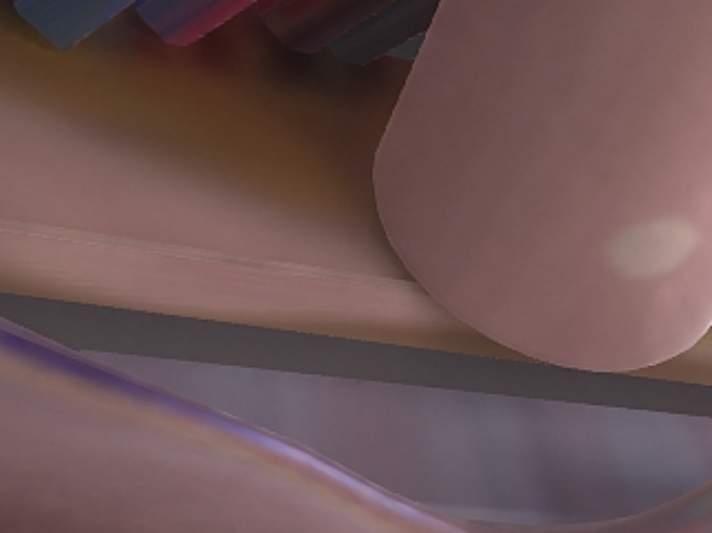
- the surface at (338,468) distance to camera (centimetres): 19
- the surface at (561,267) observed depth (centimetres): 26
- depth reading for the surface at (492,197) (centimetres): 26
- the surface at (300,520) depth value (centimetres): 18
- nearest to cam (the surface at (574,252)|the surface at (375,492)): surface at (375,492)
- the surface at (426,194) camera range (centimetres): 27
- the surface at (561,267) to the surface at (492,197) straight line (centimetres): 2
